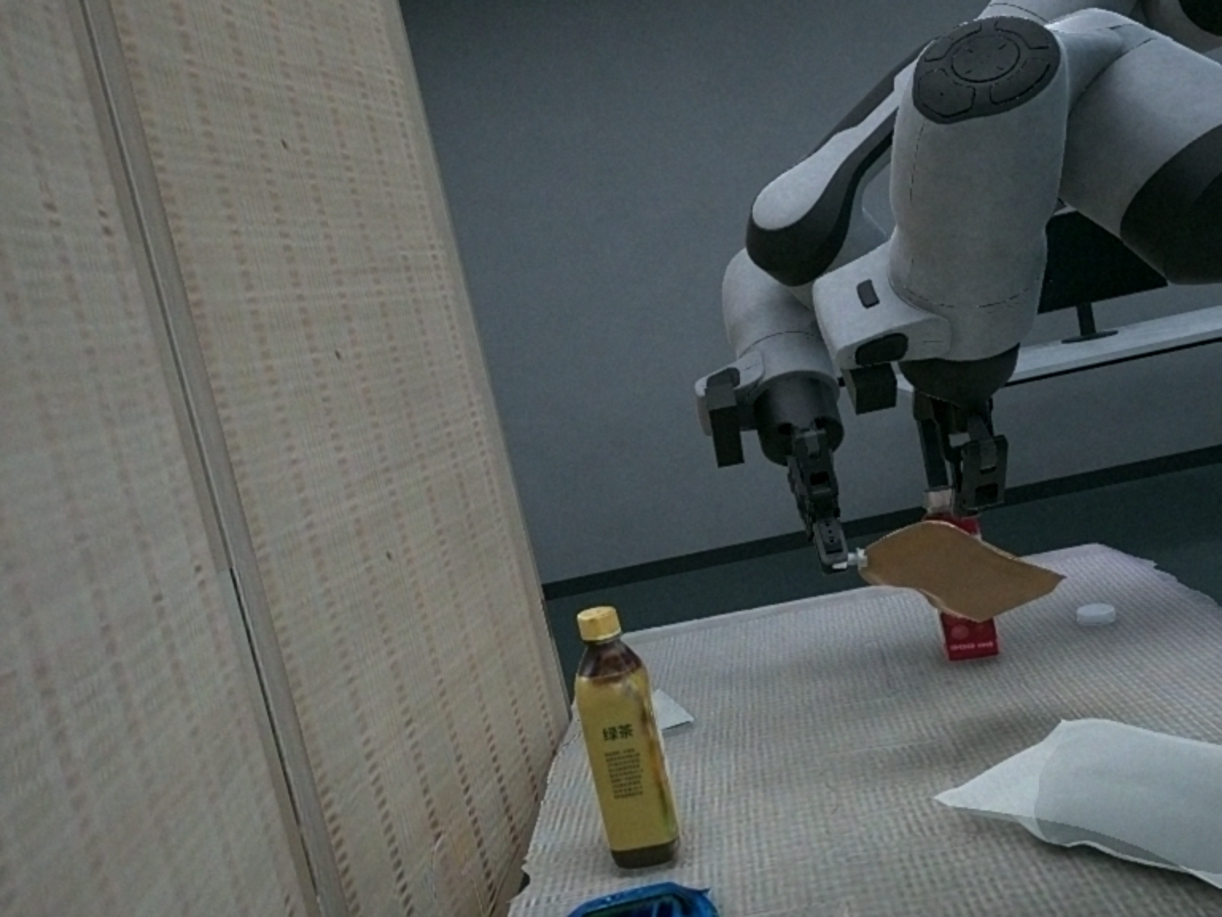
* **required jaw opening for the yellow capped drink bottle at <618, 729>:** 6.0 cm
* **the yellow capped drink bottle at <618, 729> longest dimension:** 18.4 cm
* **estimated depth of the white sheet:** 74.5 cm
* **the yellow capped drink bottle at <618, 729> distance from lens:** 84.3 cm
